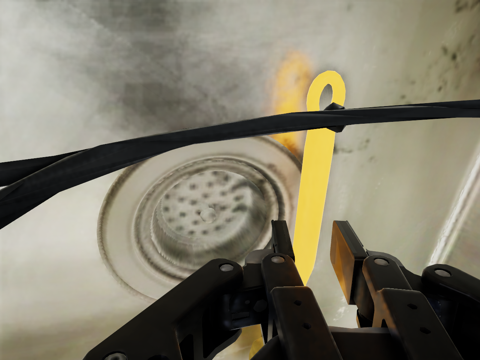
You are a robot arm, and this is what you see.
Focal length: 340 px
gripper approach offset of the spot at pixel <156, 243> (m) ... 0.012
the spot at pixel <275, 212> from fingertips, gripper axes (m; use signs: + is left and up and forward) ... 0.014, 0.002, 0.028
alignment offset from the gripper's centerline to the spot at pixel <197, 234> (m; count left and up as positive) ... 0.061, -0.017
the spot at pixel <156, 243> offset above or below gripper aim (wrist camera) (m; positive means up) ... -0.010
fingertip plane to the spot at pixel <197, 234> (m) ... 0.039
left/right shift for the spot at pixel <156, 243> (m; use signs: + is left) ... 0.079
